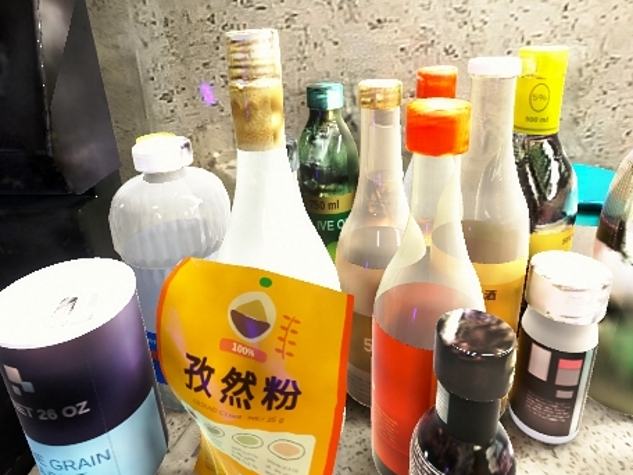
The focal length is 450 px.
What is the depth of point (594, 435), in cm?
32.2
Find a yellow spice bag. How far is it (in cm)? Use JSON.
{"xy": [279, 361], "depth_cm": 25.6}
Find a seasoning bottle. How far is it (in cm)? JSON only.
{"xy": [568, 334], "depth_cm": 28.2}
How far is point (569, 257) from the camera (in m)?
0.298
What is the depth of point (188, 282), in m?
0.265
